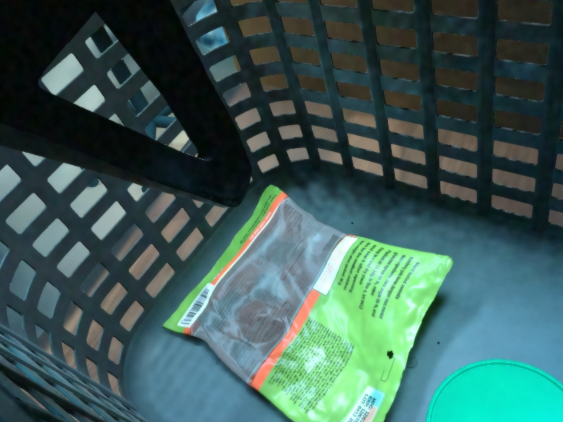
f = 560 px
Operator: I wonder if the spot at pixel (7, 386) is further away from the camera than the green packet at (329, 329). (Y/N)
Robot: N.
Operator: Pick the farther one: the spot at pixel (127, 366) or the spot at pixel (354, 93).
Robot: The spot at pixel (354, 93).
Operator: Assess if the spot at pixel (226, 27) is at a larger distance from the camera than the spot at pixel (399, 351). (Y/N)
Robot: Y.
Operator: How long would a straight line from the spot at pixel (127, 366) to the green packet at (329, 329) be (millimetres)?
Robot: 143 millimeters.
Operator: The spot at pixel (286, 9) and the spot at pixel (375, 397): distance (millimetres)?
Robot: 245 millimeters.
Operator: How far away from the viewer does the spot at pixel (286, 9) sit (millimetres)?
Robot: 360 millimeters.
